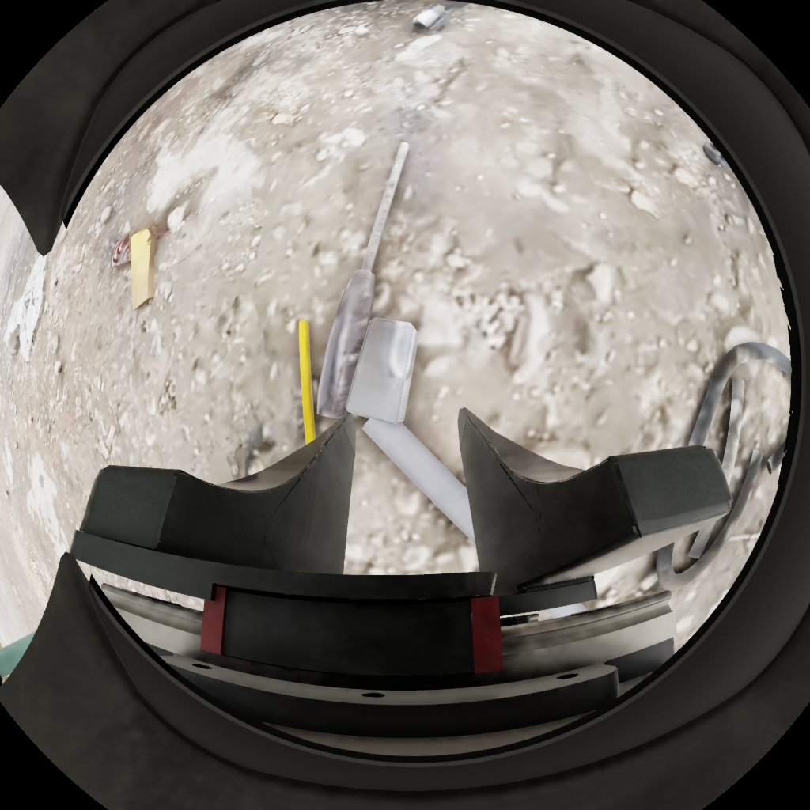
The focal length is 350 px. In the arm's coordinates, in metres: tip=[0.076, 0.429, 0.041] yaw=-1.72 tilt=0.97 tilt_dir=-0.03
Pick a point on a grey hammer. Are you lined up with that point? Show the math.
Grey hammer: at (385, 375)
Going straight down, the gripper lands at: (434, 407)
Error right in the image: about -0.028 m
Error up in the image: about 0.023 m
Image right, in the arm's axes = (cos(yaw), sin(yaw)) = (cos(-1.72), sin(-1.72)) = (-0.149, -0.989)
Image up, in the arm's axes = (-sin(yaw), cos(yaw)) = (0.989, -0.149)
Move = error right * image right + error up * image up = -0.028 * (-0.149, -0.989) + 0.023 * (0.989, -0.149) = (0.027, 0.024) m
Goal = tip + move = (0.076, 0.429) + (0.027, 0.024) = (0.103, 0.453) m
Length of the move = sqrt(0.027^2 + 0.024^2) = 0.036 m
Lined up (within 0.02 m)? 0.036 >= 0.02, so no
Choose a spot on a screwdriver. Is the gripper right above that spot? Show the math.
Screwdriver: at (339, 338)
Going straight down, the gripper lands at: (434, 407)
Error right in the image: about -0.060 m
Error up in the image: about 0.051 m
Image right, in the arm's axes = (cos(yaw), sin(yaw)) = (cos(-1.72), sin(-1.72)) = (-0.149, -0.989)
Image up, in the arm's axes = (-sin(yaw), cos(yaw)) = (0.989, -0.149)
Move = error right * image right + error up * image up = -0.060 * (-0.149, -0.989) + 0.051 * (0.989, -0.149) = (0.059, 0.052) m
Goal = tip + move = (0.076, 0.429) + (0.059, 0.052) = (0.135, 0.481) m
Length of the move = sqrt(0.059^2 + 0.052^2) = 0.079 m
Lined up (within 0.02 m)? 0.079 >= 0.02, so no
